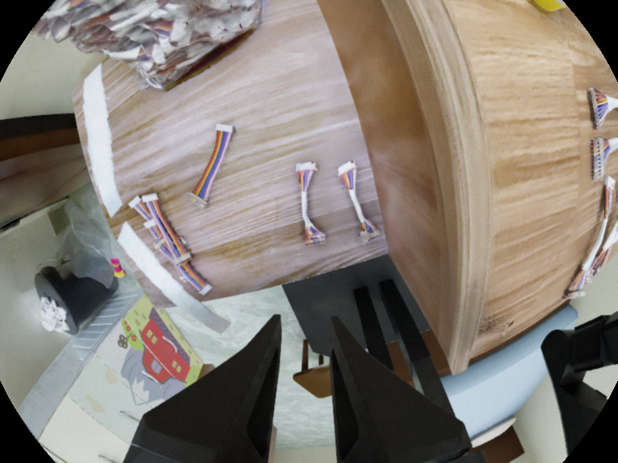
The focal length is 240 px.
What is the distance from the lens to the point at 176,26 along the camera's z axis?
0.121 meters

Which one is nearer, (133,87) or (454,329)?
(454,329)

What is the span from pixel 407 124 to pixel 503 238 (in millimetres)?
83

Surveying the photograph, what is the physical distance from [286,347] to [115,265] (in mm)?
1108

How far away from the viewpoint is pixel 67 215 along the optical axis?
0.954 m

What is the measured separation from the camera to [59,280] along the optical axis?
68.3cm

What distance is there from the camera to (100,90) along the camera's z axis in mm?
212

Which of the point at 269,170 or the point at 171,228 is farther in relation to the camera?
the point at 171,228

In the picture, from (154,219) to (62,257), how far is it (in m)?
1.437

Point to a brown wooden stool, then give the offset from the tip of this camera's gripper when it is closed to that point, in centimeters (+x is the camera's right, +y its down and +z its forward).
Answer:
(317, 378), offset (4.1, 64.8, 86.3)

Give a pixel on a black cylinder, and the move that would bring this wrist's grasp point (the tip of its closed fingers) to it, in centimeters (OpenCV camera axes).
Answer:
(55,283), offset (-123.0, 20.8, 54.4)

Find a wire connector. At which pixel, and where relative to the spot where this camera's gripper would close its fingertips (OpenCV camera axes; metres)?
[346,170], offset (0.044, -0.113, 0.155)

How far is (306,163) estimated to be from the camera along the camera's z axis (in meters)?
0.255

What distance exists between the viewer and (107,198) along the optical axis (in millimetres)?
276

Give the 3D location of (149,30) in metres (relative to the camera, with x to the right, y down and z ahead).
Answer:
(-0.145, -0.182, 0.123)

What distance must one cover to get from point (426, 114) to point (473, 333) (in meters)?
0.123

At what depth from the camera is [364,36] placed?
0.402 ft

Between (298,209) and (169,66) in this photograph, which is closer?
(169,66)

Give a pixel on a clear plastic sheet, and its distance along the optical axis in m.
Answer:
[89,241], 0.964 m

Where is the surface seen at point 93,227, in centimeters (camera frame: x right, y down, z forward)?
(-123.8, -2.1, 96.3)

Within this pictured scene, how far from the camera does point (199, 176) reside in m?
0.268
